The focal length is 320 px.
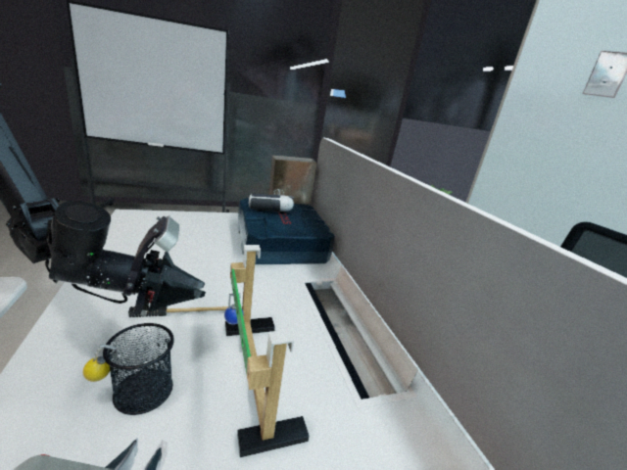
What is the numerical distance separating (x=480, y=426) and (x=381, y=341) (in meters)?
0.228

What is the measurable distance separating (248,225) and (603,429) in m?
0.825

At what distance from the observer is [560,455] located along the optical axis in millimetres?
365

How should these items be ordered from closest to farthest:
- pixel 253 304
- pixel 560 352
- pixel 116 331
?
pixel 560 352
pixel 116 331
pixel 253 304

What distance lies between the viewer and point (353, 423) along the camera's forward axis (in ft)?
1.657

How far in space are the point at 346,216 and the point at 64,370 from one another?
70.1cm

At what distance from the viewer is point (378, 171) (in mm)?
746

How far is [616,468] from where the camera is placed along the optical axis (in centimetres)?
31.5

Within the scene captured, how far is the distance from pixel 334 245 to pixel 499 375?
2.027 ft

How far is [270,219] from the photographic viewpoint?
100.0cm

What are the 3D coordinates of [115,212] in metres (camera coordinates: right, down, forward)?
(-0.690, -0.077, 1.100)

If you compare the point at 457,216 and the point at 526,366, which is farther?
the point at 457,216

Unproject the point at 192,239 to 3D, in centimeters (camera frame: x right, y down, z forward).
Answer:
(-38.4, 1.4, 100.3)

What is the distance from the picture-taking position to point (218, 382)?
53.8 cm

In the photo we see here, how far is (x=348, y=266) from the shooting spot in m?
0.909

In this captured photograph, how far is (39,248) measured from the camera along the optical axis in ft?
1.400

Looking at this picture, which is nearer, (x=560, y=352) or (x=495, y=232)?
(x=560, y=352)
